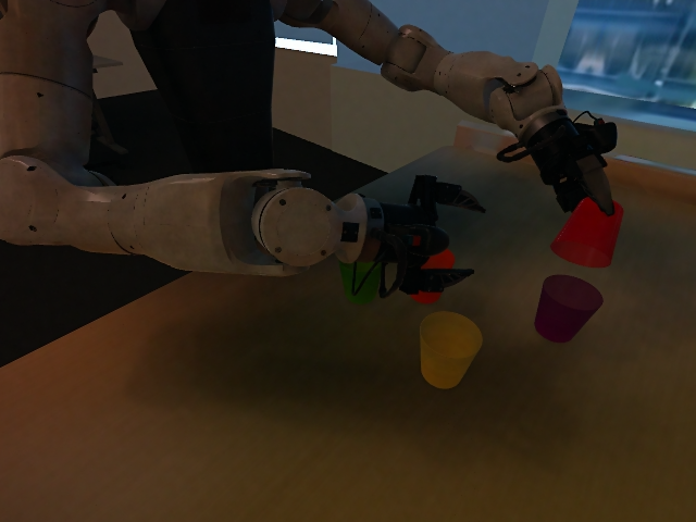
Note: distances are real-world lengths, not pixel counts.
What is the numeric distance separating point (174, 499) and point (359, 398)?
0.231 m

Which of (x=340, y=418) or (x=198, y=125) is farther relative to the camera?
(x=198, y=125)

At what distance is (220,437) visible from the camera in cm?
42.5

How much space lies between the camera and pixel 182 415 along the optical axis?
17.63 inches

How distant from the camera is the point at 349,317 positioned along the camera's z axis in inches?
23.01

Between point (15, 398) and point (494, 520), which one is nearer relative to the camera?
point (494, 520)

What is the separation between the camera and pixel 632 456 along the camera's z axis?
1.331 feet

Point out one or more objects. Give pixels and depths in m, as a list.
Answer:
- yellow plastic cup (456,339): 0.493 m
- purple plastic cup (572,301): 0.549 m
- pinkish-red plastic cup (588,240): 0.474 m

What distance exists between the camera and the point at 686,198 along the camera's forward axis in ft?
2.997

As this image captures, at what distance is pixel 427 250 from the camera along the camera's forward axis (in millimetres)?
351

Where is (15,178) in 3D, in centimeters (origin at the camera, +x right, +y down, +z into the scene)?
(-36.0, -8.9, 38.0)

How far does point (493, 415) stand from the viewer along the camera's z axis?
17.54 inches

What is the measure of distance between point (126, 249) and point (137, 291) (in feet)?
5.155

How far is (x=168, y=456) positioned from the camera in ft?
1.341

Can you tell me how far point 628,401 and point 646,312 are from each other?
21.0 cm

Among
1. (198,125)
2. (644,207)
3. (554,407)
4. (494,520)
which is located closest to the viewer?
(494,520)

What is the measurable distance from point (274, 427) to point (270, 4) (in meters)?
0.653

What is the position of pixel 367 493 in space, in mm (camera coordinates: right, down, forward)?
(20, 250, 377)
